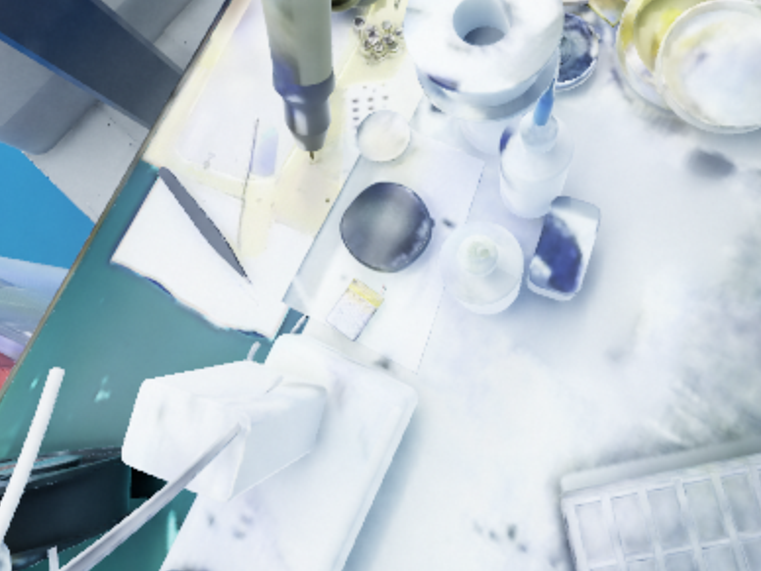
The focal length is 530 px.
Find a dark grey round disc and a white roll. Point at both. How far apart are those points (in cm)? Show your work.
Dark grey round disc: pixel (387, 228), depth: about 28.2 cm
White roll: pixel (473, 22), depth: about 23.4 cm
Offset across the image: about 10.1 cm
Depth offset = 28.2 - 23.4 = 4.8 cm
Distance = sqrt(offset across the image^2 + depth offset^2) = sqrt(10.1^2 + 4.8^2) = 11.2 cm
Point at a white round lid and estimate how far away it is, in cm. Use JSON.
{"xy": [738, 63], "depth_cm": 27.4}
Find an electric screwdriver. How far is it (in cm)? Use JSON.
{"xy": [295, 59], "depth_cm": 29.7}
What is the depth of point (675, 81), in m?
0.275
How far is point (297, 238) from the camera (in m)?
0.375
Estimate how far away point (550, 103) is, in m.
0.178
